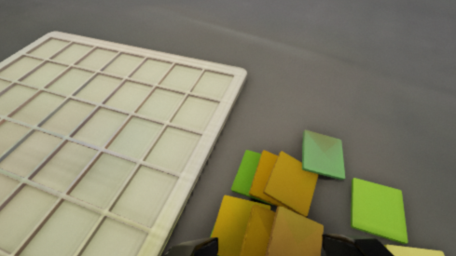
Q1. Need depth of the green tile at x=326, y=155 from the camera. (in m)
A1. 0.130 metres or so.

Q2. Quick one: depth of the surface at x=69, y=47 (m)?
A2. 0.211 metres.

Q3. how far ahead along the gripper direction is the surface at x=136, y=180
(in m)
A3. 0.039 metres forward.

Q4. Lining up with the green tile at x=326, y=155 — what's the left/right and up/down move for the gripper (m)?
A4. Move 0.037 metres to the right and 0.030 metres up to align with the green tile at x=326, y=155.

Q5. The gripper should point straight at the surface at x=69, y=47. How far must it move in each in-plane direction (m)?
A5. Move 0.197 metres to the left and 0.127 metres up.

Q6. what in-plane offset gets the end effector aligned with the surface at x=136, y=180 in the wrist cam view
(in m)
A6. 0.080 metres to the left and 0.016 metres up, then it's aligned.

